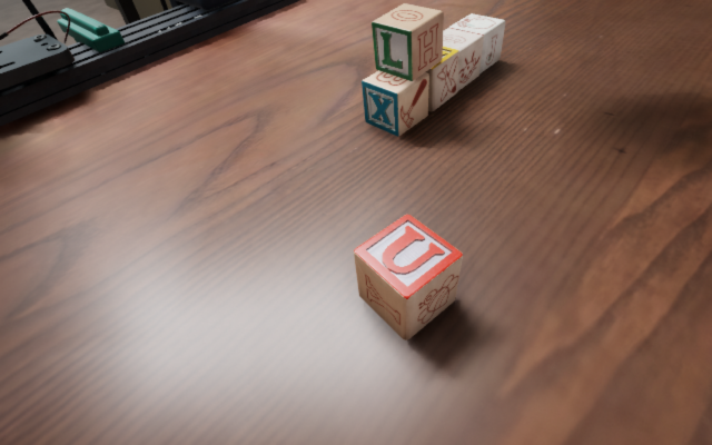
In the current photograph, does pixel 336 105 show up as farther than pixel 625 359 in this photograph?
Yes

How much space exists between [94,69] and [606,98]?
0.398 metres

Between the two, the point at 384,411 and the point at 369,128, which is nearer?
the point at 384,411

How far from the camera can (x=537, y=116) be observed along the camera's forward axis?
255mm

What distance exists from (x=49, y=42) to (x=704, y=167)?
0.467 m

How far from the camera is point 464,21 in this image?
296mm

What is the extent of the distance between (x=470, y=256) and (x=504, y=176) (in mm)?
61

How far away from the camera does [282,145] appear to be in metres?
0.260

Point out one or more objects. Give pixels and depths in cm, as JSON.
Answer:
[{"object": "block", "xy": [395, 110], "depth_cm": 24.2}]

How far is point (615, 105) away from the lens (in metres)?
0.255

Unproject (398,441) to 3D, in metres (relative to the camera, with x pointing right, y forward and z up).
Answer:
(0.014, 0.133, -0.072)

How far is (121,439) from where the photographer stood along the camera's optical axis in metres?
0.142

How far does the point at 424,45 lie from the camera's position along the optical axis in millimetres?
231

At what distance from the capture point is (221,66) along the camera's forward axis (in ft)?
1.166

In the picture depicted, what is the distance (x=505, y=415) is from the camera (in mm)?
135

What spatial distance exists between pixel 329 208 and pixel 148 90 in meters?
0.223

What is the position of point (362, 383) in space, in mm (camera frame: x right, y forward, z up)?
(2, 148, -58)

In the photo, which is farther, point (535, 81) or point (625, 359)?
point (535, 81)
